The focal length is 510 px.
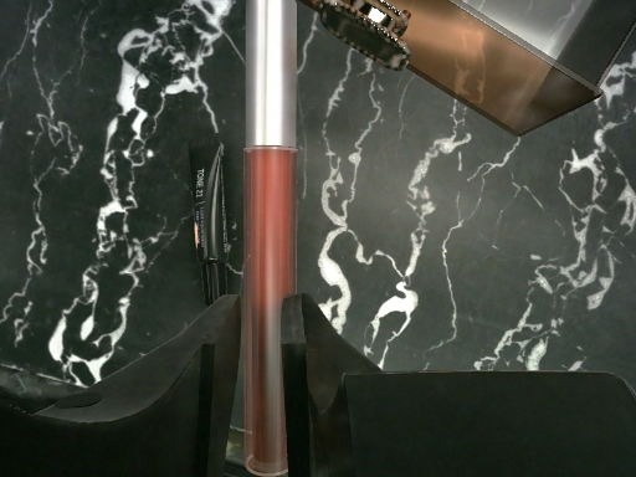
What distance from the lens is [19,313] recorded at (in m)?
0.305

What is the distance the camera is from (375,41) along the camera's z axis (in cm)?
19.0

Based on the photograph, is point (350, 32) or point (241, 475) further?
point (241, 475)

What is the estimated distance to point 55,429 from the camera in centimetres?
4.5

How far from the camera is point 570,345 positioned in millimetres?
311

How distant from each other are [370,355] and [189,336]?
0.214 m

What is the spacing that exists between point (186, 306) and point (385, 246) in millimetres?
125

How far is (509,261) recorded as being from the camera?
310mm

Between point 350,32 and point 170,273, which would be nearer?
point 350,32

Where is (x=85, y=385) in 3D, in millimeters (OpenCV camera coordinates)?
(-140, 88, 306)

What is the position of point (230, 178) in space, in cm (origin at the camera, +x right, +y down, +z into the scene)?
(-5.3, -3.6, 30.7)

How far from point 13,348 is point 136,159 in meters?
0.135

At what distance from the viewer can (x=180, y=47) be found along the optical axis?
0.307 metres

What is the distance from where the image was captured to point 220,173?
0.955ft

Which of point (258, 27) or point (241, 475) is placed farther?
point (241, 475)

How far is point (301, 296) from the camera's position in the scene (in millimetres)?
143

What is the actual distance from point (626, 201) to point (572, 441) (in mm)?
329

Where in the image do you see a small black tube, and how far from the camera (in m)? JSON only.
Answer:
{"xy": [211, 174], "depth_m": 0.291}
